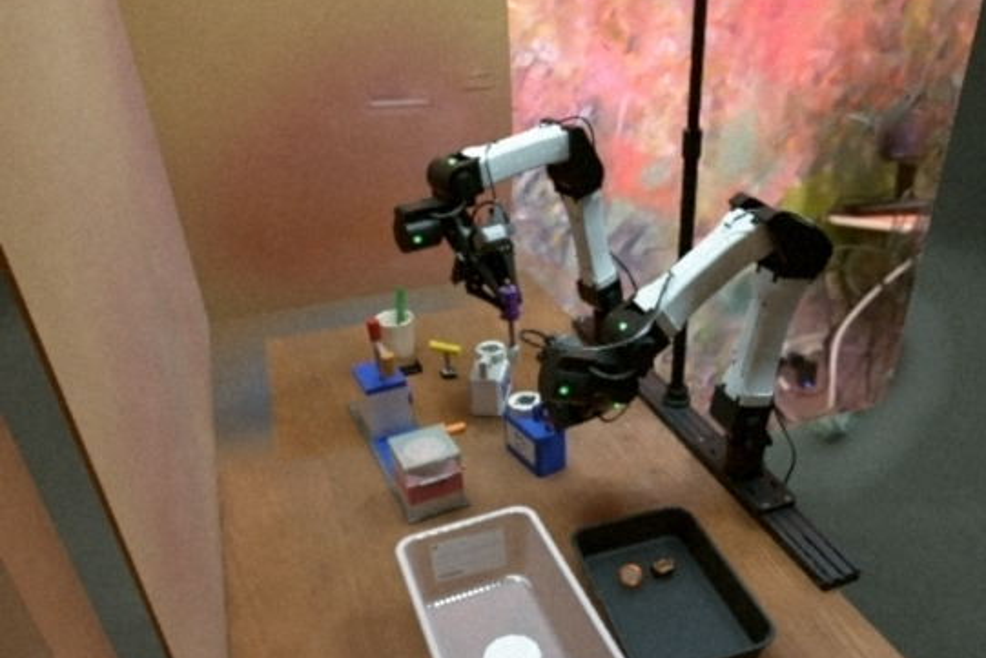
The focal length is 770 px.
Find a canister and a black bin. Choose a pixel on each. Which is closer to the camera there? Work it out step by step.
Canister: at (496, 380), depth ≈ 136.6 cm
Black bin: at (708, 591), depth ≈ 103.4 cm
Depths: 103.4 < 136.6
Answer: black bin
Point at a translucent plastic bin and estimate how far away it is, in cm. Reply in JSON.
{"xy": [449, 591], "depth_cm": 102.6}
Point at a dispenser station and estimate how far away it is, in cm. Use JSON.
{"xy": [423, 467], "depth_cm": 112.3}
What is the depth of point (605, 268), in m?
1.49
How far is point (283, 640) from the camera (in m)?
0.97
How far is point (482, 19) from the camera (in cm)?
166.9
